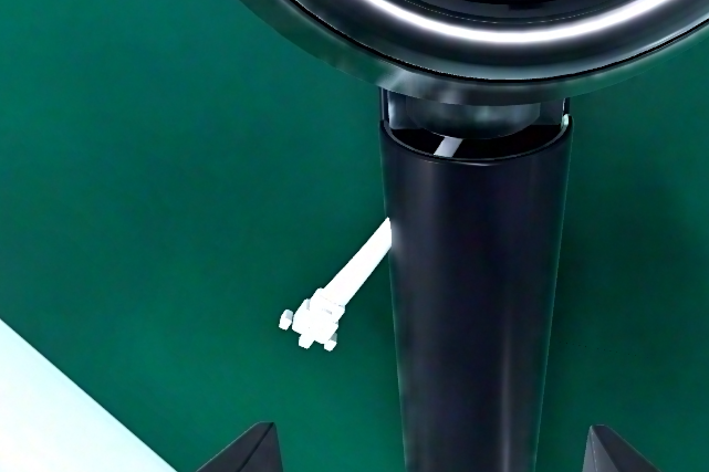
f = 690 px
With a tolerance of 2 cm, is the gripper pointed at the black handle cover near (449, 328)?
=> Yes
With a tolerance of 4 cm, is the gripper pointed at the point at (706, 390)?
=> No
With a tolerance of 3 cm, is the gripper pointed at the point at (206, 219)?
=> No
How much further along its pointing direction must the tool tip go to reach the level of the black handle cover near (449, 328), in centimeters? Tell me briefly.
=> 2.8 cm.
